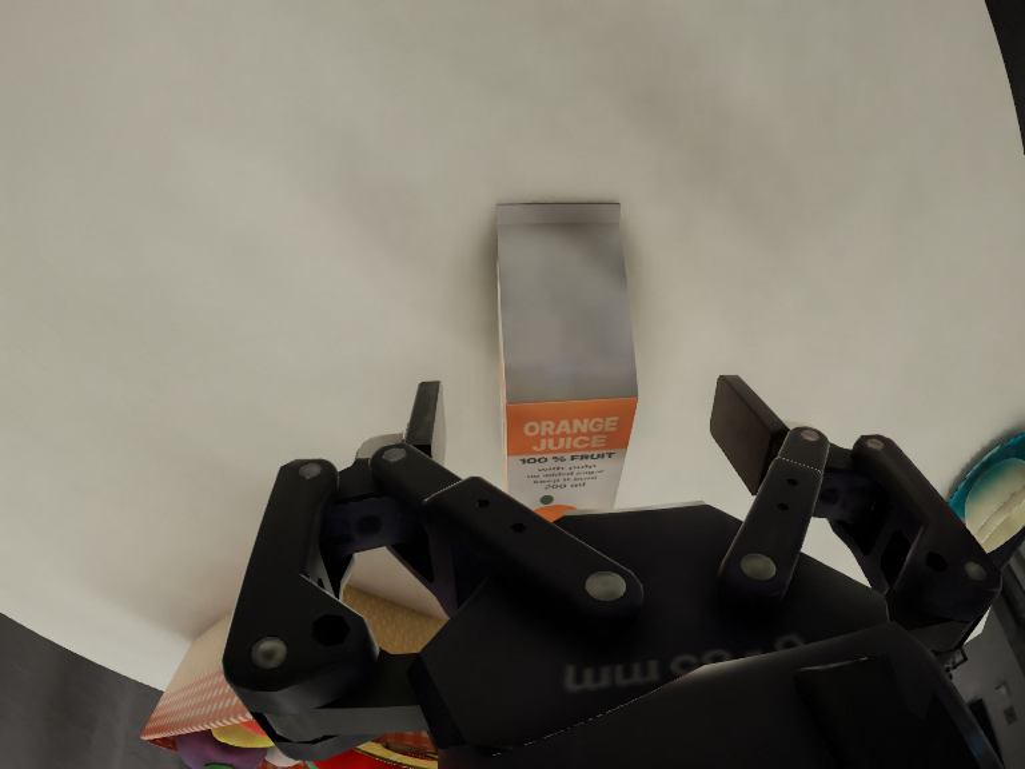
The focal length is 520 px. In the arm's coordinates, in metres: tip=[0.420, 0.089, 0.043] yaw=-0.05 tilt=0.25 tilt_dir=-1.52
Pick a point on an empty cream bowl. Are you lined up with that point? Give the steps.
Empty cream bowl: at (982, 495)
Where the gripper would land: (569, 354)
Offset right in the picture ≈ 0.322 m
Offset up in the picture ≈ -0.119 m
Picture right, in the arm's axes = (cos(yaw), sin(yaw)) = (cos(-0.05), sin(-0.05)) = (0.999, -0.050)
Picture up, in the arm's axes = (-sin(yaw), cos(yaw)) = (0.050, 0.999)
Move = offset right × picture right + offset up × picture up = 0.322 × (0.999, -0.050) + (-0.119) × (0.050, 0.999) = (0.316, -0.135) m
New position = tip + move = (0.420, 0.089) + (0.316, -0.135) = (0.736, -0.046) m
Distance to move = √(0.316² + (-0.135)²) = 0.344 m
Lined up (within 0.02 m)? 0.344 ≥ 0.02, so no
